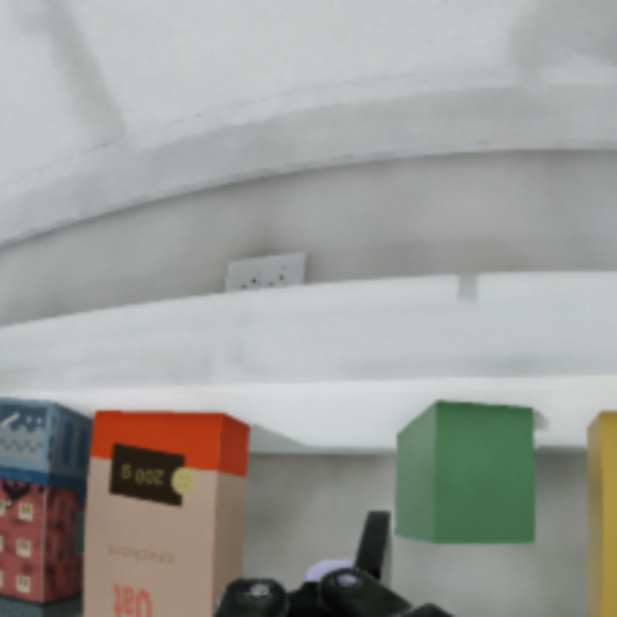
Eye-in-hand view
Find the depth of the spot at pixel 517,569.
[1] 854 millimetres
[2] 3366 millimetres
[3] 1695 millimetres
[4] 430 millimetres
4
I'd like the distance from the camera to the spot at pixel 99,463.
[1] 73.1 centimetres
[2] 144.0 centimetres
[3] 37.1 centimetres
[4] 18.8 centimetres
3
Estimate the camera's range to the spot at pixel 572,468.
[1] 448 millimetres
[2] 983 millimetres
1
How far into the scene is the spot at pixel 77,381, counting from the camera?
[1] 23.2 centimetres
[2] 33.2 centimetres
2
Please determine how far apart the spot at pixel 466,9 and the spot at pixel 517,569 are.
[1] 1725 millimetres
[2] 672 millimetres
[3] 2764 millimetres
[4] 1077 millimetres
2
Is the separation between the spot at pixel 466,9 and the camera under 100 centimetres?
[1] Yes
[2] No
1
